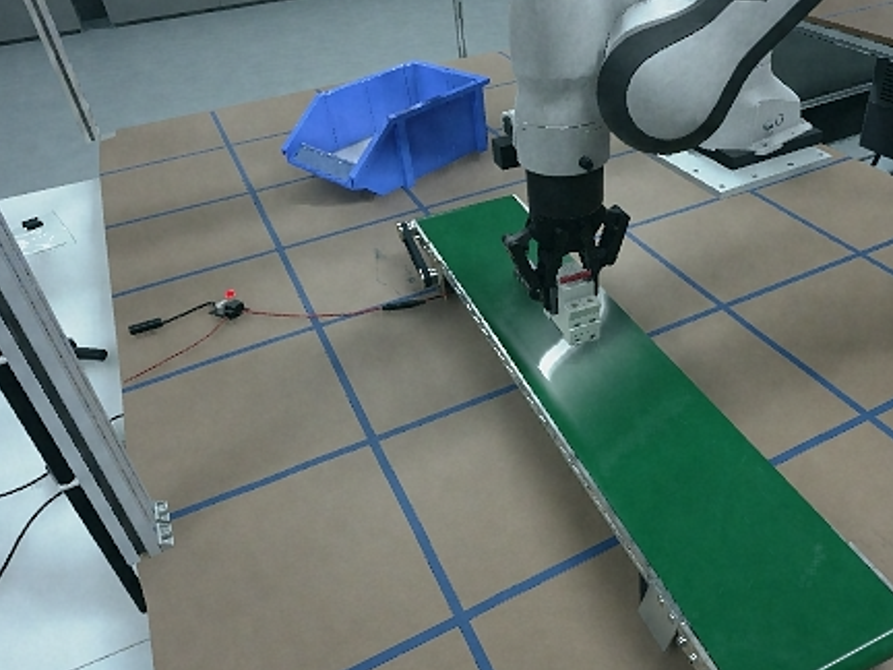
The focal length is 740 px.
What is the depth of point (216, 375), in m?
0.915
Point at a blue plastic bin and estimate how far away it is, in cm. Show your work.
Pixel: (406, 149)
Edges: (295, 165), (483, 98)
Apparent span = sqrt((483 - 295)^2 + (165 - 98)^2) = 200 px
Real span ≈ 35.7 cm
Distance from the camera = focal length * real span / apparent span = 740 * 35.7 / 200 = 132.1 cm
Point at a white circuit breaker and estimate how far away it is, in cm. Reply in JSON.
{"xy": [579, 321], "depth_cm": 77.6}
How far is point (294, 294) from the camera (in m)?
1.053
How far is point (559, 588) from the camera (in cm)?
65.4
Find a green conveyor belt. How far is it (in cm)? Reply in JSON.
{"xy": [664, 453], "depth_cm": 68.4}
